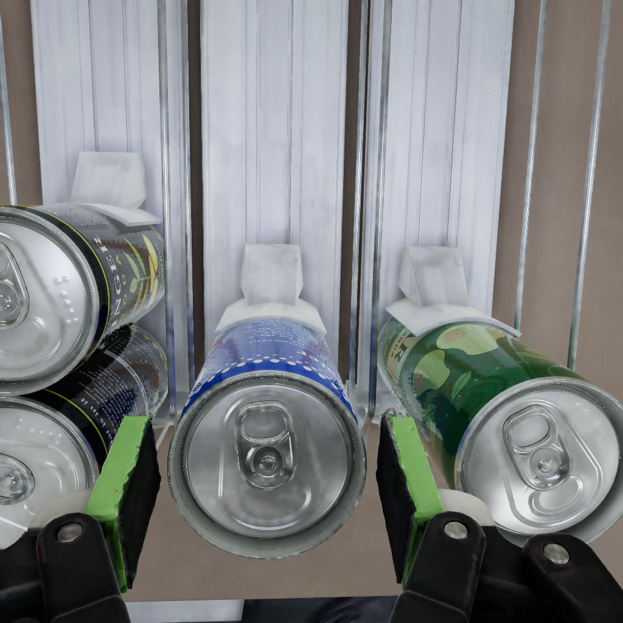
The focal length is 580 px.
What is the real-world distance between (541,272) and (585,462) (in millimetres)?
152

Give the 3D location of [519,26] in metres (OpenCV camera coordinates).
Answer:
(0.098, -0.134, 0.273)

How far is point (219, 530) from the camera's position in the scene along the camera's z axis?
0.157 metres

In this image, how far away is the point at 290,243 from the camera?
0.273 m

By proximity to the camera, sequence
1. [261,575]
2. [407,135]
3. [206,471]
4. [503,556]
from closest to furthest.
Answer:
[503,556] < [206,471] < [407,135] < [261,575]

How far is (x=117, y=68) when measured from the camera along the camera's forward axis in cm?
25.5

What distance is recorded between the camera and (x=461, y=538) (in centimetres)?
11.5

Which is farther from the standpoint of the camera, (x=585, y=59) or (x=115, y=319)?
(x=585, y=59)

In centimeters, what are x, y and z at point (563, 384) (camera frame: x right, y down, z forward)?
(6.9, 2.0, 15.8)

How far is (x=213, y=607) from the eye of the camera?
47.0 cm

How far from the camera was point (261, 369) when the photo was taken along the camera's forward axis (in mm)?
151

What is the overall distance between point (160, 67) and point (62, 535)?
0.146m

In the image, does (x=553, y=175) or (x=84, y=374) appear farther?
(x=553, y=175)

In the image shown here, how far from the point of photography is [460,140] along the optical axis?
270 millimetres

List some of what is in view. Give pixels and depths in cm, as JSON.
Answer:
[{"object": "blue water can", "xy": [286, 396], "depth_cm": 15.1}]

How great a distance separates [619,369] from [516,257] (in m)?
0.083

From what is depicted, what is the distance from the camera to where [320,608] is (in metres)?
0.457

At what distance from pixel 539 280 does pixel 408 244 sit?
7.3cm
